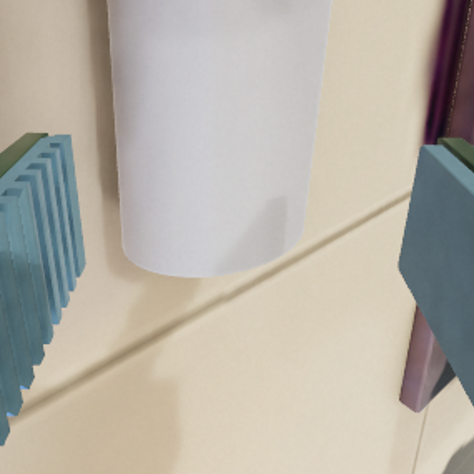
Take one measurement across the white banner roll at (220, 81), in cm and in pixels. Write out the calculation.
Physical size ≈ 4.8 cm
Edge pixels: (113, 81), (322, 81)
Apparent size = 322 − 113 = 209 px
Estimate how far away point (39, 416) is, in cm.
15.2
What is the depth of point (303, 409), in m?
0.262
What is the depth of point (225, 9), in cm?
9.5
